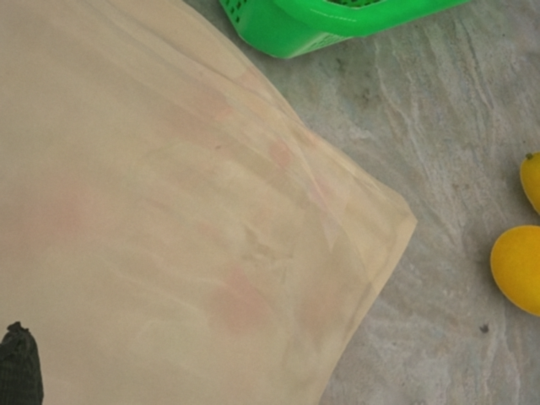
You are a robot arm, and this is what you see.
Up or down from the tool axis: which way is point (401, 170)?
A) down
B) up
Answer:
A) down
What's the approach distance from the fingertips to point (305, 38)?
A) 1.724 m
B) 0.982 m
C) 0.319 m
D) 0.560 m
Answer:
C) 0.319 m
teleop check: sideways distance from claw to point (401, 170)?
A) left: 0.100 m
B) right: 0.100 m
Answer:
B) right: 0.100 m
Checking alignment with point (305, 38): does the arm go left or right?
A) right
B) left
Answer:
A) right
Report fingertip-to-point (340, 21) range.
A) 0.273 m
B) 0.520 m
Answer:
A) 0.273 m
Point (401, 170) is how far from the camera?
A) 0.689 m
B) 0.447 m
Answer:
B) 0.447 m
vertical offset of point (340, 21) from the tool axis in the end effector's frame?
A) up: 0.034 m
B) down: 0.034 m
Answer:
A) up: 0.034 m
